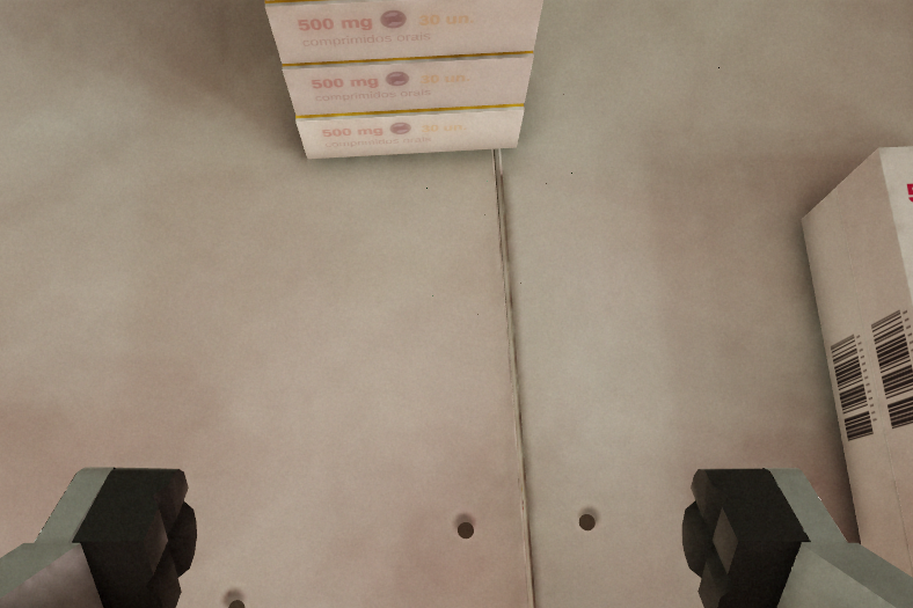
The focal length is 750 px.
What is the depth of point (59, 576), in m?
0.097
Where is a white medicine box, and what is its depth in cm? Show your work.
Position in the image: (413, 73)
Opposite edges: (288, 89), (529, 77)
Size in pixels = √((529 − 288)² + (89 − 77)²) = 241 px
Physical size ≈ 6.9 cm
Distance from the camera = focal length × physical size ÷ size in pixels = 750 × 6.9 ÷ 241 = 21.5 cm
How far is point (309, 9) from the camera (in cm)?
18.6
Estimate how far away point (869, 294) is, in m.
0.206
